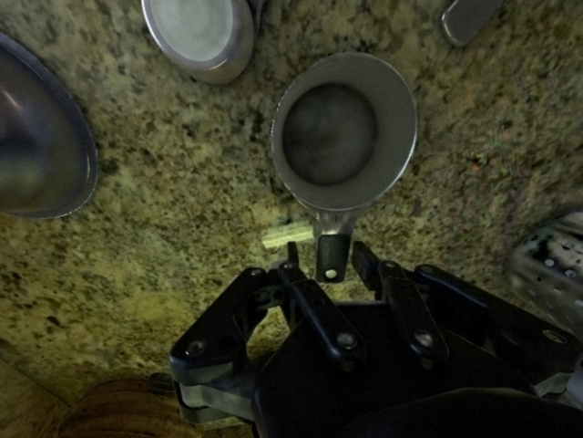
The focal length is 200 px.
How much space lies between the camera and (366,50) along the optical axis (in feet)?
0.451

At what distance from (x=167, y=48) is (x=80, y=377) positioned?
1.404ft

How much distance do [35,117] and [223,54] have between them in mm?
131

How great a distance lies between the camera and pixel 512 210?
0.193 m

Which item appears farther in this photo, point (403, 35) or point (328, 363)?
point (403, 35)

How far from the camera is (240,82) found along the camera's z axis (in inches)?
5.62

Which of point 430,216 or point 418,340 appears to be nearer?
point 418,340

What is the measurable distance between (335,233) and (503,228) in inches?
7.56

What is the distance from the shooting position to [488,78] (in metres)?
0.147

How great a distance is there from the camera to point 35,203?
15.1 cm

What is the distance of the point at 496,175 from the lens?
178mm

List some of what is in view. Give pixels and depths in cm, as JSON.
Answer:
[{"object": "metal cup", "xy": [322, 131], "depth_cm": 15.7}]

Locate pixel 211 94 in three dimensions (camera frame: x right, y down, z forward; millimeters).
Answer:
(-58, -90, 145)

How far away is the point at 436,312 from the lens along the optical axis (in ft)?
0.364

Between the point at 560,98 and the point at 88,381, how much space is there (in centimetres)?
61.2

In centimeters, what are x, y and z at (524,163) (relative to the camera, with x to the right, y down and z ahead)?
(20.3, -4.8, 17.4)

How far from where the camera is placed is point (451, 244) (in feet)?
0.681
